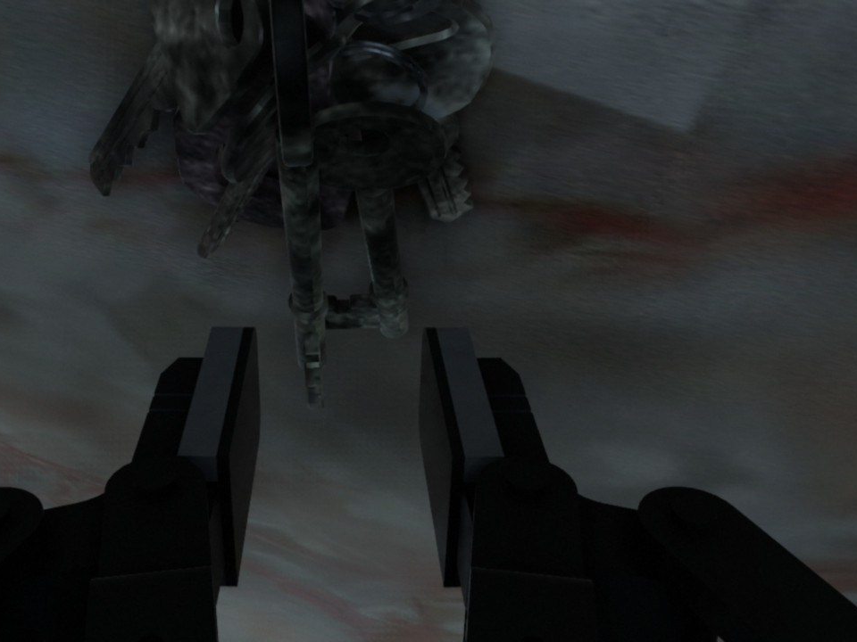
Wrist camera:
finger alignment to the spot at (486, 84):
Right: 21 mm, up: 48 mm.
remaining end effector advance to the spot at (41, 341):
95 mm.
lateral gap from the jaws to the spot at (41, 341):
Left: 78 mm.
fingertips → the spot at (789, 273):
78 mm.
TCP to the spot at (486, 84) along tool axis:
10 mm.
